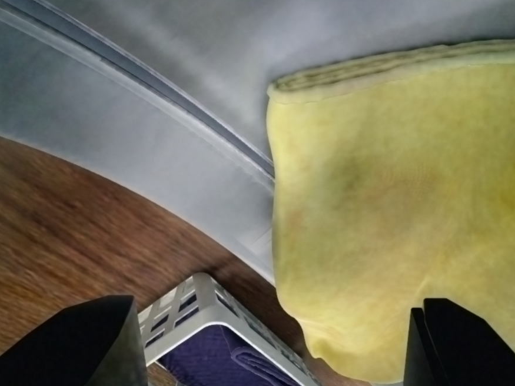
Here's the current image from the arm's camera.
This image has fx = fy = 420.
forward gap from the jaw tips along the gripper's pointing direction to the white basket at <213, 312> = 0.066 meters
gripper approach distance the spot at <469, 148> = 0.034 meters
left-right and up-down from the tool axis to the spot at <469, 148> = right 0.047 meters, up 0.022 meters
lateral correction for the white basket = left
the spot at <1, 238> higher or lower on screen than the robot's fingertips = higher
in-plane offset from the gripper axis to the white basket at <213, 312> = left 0.031 meters, down 0.062 meters
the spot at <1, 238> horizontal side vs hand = left
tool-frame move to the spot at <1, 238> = left 0.136 meters, down 0.051 meters, forward 0.102 meters
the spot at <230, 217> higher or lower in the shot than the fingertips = higher
